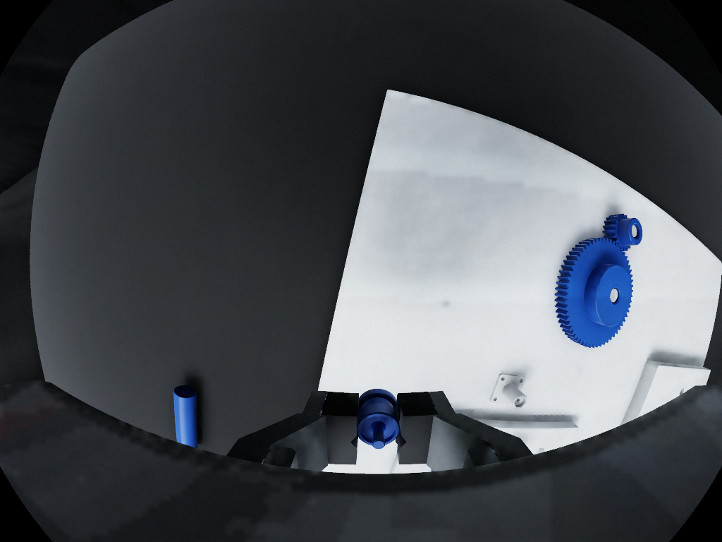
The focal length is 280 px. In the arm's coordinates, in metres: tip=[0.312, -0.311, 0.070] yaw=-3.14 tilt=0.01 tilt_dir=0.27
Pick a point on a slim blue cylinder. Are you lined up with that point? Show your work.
Slim blue cylinder: pixel (185, 427)
Where the gripper would land: (375, 359)
Gap right in the picture ~ -0.115 m
Gap up in the picture ~ -0.056 m
Picture right, in the arm's axes = (cos(yaw), sin(yaw)) = (cos(-3.14), sin(-3.14)) = (-1.000, -0.002)
Picture up, in the arm's axes = (-sin(yaw), cos(yaw)) = (0.002, -1.000)
Move = gap right * picture right + gap up * picture up = -0.115 * (-1.000, -0.002) + (-0.056) * (0.002, -1.000) = (0.115, 0.056) m
Goal = tip + move = (0.312, -0.311) + (0.115, 0.056) = (0.427, -0.255) m
Distance to move = sqrt(0.115**2 + 0.056**2) = 0.128 m
Lined up (within 0.02 m)? 0.128 >= 0.02, so no
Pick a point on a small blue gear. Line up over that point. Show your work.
Small blue gear: pixel (620, 224)
Where the gripper would land: (375, 359)
Gap right in the picture ~ 0.141 m
Gap up in the picture ~ 0.073 m
Picture right, in the arm's axes = (cos(yaw), sin(yaw)) = (cos(-3.14), sin(-3.14)) = (-1.000, -0.002)
Picture up, in the arm's axes = (-sin(yaw), cos(yaw)) = (0.002, -1.000)
Move = gap right * picture right + gap up * picture up = 0.141 * (-1.000, -0.002) + 0.073 * (0.002, -1.000) = (-0.141, -0.073) m
Goal = tip + move = (0.312, -0.311) + (-0.141, -0.073) = (0.171, -0.384) m
Distance to move = sqrt((-0.141)**2 + (-0.073)**2) = 0.159 m
Lined up to begin with (within 0.02 m)? 0.159 >= 0.02, so no
